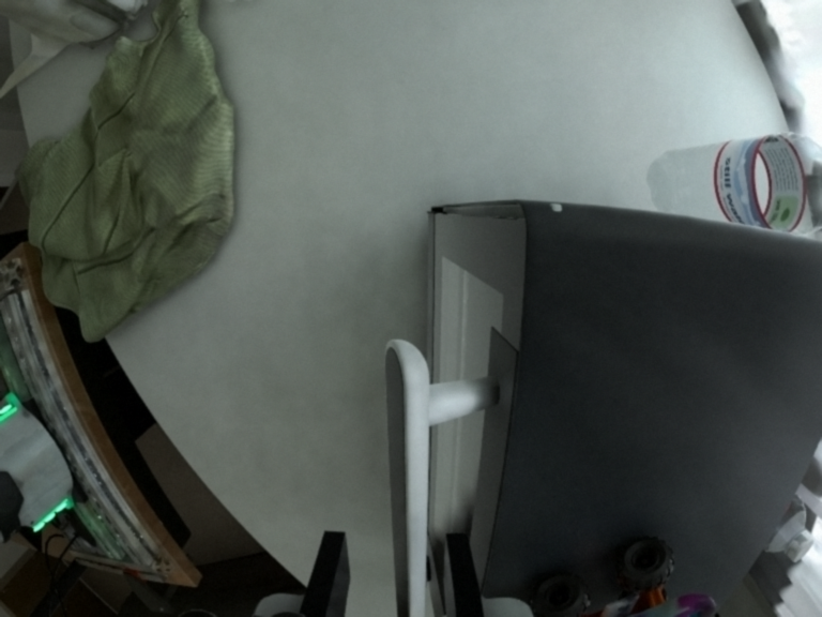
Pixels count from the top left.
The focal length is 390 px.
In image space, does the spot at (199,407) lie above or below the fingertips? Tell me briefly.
In the picture, the spot at (199,407) is above the fingertips.
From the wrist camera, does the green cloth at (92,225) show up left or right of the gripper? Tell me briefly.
The green cloth at (92,225) lies to the gripper's left.
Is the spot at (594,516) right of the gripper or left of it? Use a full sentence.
For alignment with the spot at (594,516), the direction of travel is right.
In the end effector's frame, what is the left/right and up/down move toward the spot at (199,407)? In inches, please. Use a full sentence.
Move the gripper 8.5 inches to the left and 1.5 inches down.
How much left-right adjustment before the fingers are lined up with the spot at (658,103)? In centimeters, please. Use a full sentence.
The sideways correction needed to align the end effector with the spot at (658,103) is 22.8 centimeters to the right.
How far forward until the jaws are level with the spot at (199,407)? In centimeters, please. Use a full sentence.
The forward distance from the fingertips along the tool axis to the spot at (199,407) is 24.5 centimeters.
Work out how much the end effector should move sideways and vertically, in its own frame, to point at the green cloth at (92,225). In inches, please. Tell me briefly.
Shift 11.9 inches to the left and 5.8 inches up.
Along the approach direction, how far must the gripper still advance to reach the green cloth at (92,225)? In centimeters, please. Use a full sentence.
The remaining forward travel before the fingers are even with the green cloth at (92,225) is 18.3 centimeters.
